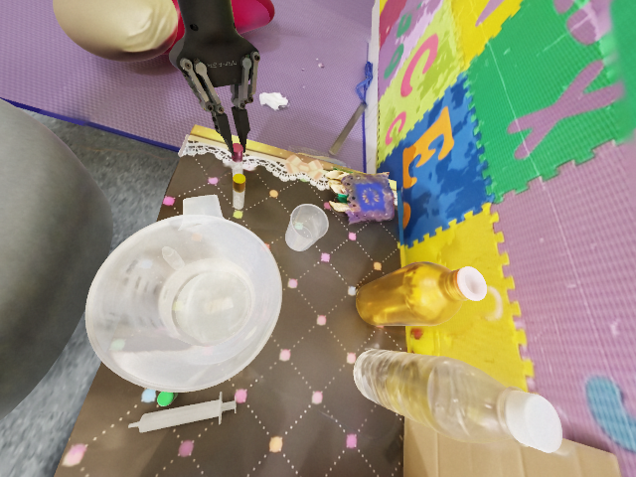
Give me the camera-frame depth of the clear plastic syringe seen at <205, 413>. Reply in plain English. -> It's about 0.268 m away.
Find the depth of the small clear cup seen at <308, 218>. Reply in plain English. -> I'd estimate 0.384 m.
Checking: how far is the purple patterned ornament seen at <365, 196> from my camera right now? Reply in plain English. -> That's 0.442 m.
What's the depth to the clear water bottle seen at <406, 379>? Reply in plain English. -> Close to 0.241 m.
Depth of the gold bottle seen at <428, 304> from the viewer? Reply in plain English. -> It's about 0.253 m away.
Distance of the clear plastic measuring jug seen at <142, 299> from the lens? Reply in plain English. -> Approximately 0.228 m.
